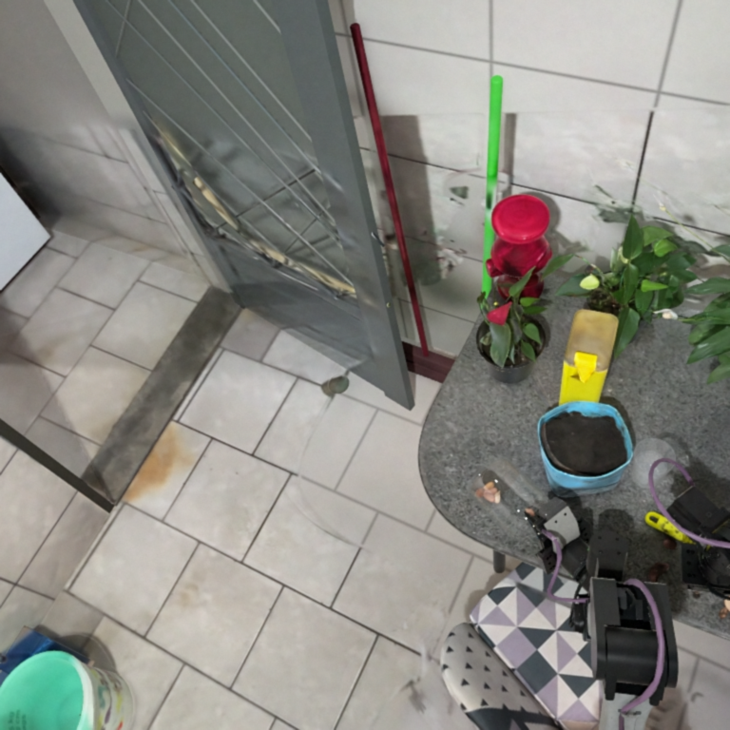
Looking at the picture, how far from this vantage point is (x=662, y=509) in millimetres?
995

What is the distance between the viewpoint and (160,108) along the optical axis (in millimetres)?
1833

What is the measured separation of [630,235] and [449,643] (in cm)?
87.4

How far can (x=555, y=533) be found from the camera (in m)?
1.181

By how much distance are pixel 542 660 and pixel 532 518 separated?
428 mm

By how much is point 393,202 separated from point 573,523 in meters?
0.954

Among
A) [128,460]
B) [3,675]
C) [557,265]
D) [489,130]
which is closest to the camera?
[557,265]

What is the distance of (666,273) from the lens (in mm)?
1348

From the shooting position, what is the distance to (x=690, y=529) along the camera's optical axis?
1.070 metres

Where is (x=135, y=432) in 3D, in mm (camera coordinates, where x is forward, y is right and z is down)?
(2467, -786, 233)

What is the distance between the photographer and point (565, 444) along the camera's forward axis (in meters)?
1.329

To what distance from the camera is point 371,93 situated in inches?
61.64

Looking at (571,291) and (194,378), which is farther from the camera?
(194,378)

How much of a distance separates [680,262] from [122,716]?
1.817 m

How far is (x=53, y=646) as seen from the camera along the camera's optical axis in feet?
6.897

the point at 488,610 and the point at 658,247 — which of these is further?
the point at 488,610

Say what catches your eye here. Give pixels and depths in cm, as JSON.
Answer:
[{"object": "red broom", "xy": [415, 361], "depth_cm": 237.1}, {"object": "peace lily", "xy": [713, 337], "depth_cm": 115.9}, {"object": "red anthurium", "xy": [501, 349], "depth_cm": 132.6}]

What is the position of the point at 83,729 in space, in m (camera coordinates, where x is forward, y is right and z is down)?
(1.788, -0.700, 0.905)
